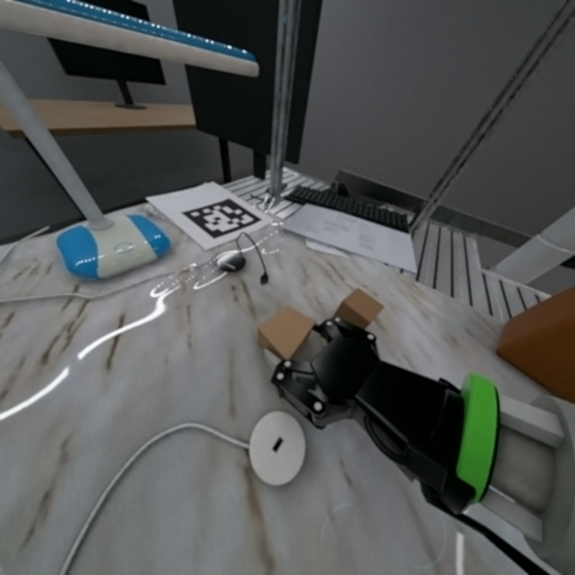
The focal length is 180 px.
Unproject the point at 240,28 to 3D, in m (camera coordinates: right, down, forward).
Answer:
(-0.125, -0.692, 0.484)

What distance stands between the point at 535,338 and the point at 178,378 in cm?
52.6

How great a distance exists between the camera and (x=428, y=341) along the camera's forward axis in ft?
1.085

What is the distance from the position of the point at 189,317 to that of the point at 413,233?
709 mm

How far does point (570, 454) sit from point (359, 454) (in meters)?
0.176

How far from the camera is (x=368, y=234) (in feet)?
1.765

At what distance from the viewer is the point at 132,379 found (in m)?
0.234

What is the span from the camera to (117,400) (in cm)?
21.8

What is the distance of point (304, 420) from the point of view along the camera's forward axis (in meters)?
0.230

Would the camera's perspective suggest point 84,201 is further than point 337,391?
Yes

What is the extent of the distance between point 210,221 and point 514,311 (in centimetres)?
77.3

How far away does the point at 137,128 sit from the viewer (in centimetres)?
103.0

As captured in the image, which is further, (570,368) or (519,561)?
(570,368)

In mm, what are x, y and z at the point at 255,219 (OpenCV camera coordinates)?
(-92, -196, 524)

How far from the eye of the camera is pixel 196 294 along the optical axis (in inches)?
13.13

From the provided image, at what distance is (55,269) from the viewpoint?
328 mm

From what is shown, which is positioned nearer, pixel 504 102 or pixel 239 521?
pixel 239 521

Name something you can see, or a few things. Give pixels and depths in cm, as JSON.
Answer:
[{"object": "light-brown block", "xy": [274, 334], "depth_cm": 24.2}, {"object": "white round docking station", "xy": [276, 448], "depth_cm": 19.4}, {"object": "white printed paper sheet", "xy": [379, 242], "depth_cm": 52.0}, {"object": "black keyboard", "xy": [385, 216], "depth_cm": 63.1}]
